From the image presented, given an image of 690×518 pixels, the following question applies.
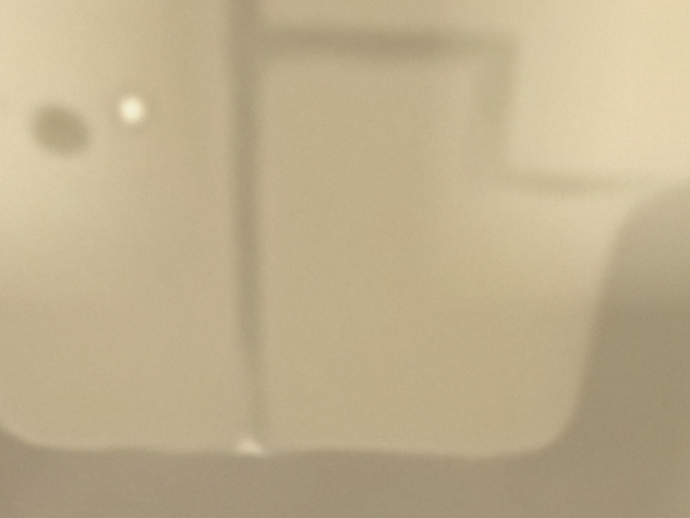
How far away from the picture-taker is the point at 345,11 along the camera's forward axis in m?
0.068

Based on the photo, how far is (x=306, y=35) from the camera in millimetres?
69

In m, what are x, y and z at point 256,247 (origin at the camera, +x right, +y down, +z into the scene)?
(-0.007, -0.001, 0.078)

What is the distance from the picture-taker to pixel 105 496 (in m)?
0.092

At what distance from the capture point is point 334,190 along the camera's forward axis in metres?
0.075

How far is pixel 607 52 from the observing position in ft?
0.230

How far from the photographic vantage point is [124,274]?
7.9 cm

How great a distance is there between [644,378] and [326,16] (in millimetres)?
41

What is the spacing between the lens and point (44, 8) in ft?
0.219

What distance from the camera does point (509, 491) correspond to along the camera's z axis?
9.3 centimetres

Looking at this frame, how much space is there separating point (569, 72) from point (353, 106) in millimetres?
15

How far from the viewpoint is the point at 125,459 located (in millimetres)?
90

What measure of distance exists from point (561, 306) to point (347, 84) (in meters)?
0.026

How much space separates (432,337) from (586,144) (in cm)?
2.0

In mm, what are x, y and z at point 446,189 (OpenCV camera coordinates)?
(7, -5, 75)

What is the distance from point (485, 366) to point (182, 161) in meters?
0.030

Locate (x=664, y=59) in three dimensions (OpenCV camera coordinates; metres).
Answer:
(0.021, -0.013, 0.070)
